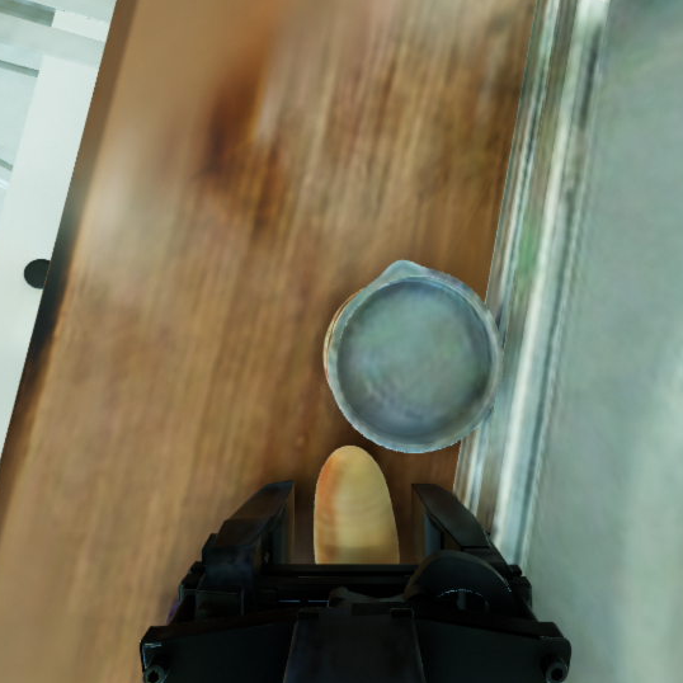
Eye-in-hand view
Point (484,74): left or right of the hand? right
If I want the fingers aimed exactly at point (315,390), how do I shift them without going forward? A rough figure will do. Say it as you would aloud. left two centimetres, up five centimetres
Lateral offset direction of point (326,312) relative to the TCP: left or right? left
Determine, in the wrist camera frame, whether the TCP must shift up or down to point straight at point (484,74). up
